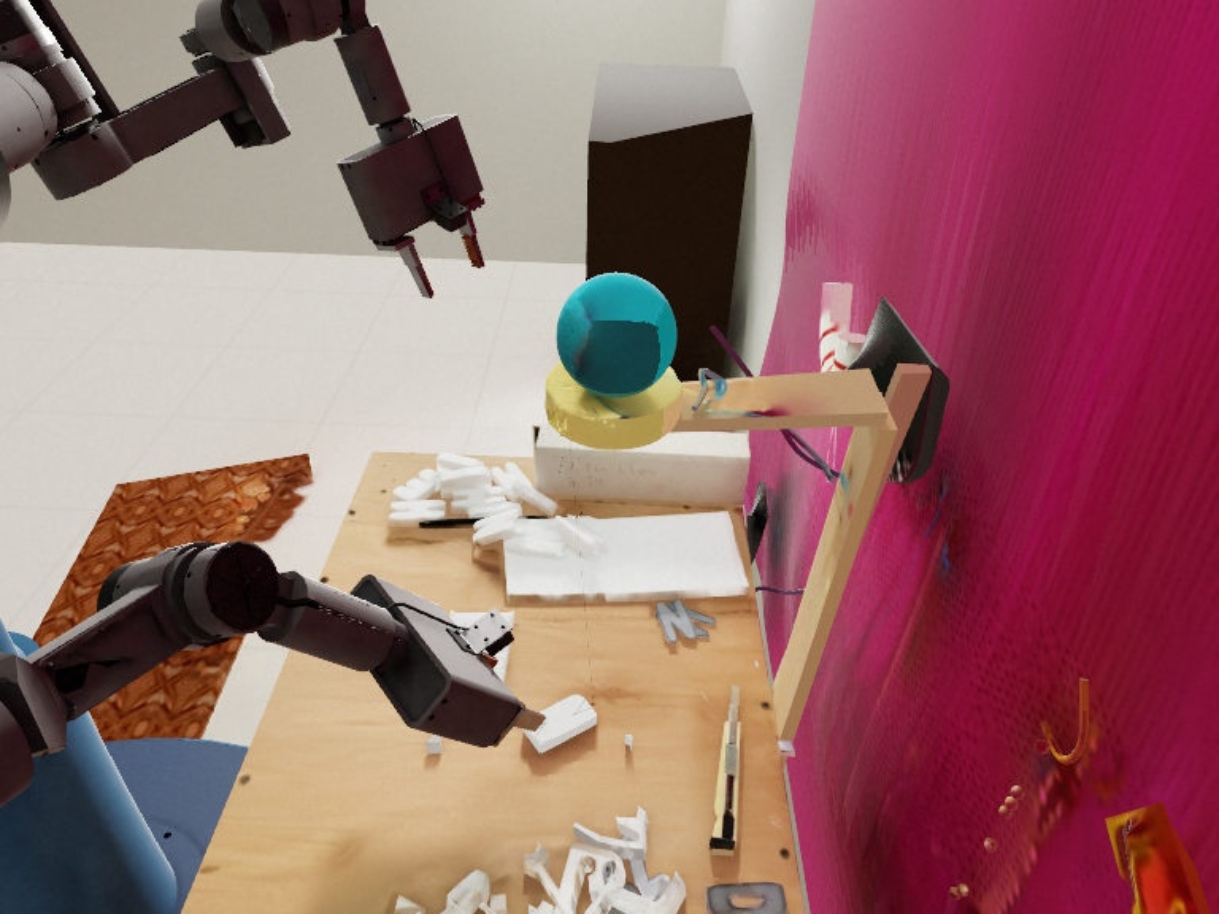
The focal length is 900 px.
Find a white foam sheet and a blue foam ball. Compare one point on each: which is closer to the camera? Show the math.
White foam sheet: at (651, 545), depth ≈ 104.3 cm
Blue foam ball: at (626, 340), depth ≈ 58.5 cm
Depths: 58.5 < 104.3
Answer: blue foam ball
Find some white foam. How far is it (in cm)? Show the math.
Position in the image: (532, 545)
Edge pixels: (511, 538), (561, 544)
Apparent span = √((561 - 511)² + (544 - 538)²) = 50 px
True span ≈ 5.8 cm
Depth = focal length × true span / apparent span = 900 × 5.8 / 50 = 104.4 cm
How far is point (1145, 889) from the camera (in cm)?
44.9
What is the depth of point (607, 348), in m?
0.59
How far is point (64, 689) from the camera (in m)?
0.50
